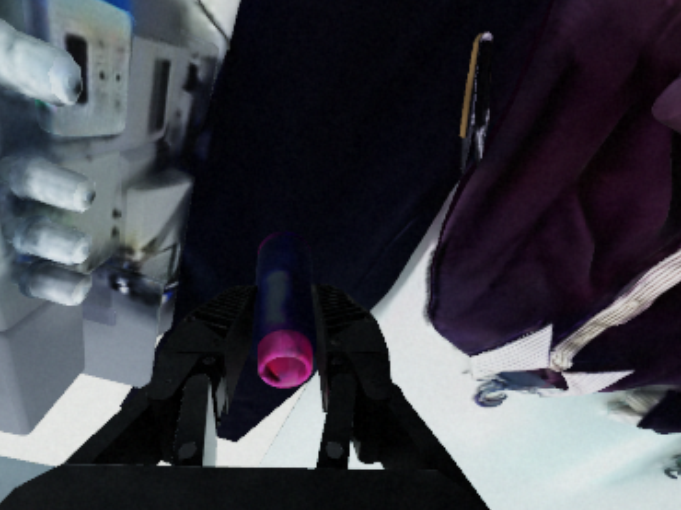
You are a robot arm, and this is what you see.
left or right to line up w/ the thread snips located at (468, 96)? right
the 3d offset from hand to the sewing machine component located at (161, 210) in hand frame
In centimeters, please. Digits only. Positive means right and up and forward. -11.7, 3.1, 11.0
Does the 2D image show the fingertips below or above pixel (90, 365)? above
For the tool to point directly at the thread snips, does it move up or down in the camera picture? up
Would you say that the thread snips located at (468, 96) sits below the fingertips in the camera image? no
